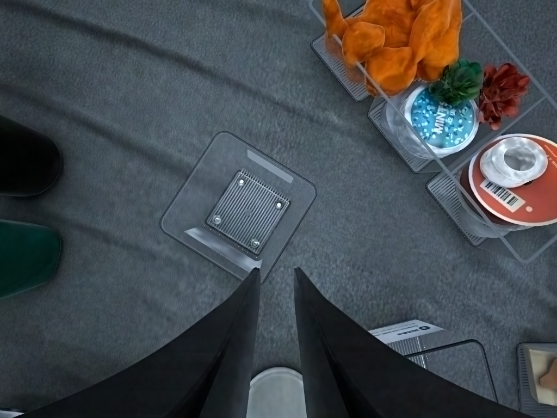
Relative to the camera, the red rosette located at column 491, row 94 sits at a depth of 25 cm.
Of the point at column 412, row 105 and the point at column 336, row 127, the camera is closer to the point at column 412, row 105.
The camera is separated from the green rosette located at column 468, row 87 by 25 cm.
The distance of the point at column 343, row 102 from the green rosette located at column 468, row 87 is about 12 cm.
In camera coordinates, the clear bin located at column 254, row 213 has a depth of 28 cm.
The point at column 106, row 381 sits 4 cm from the camera.
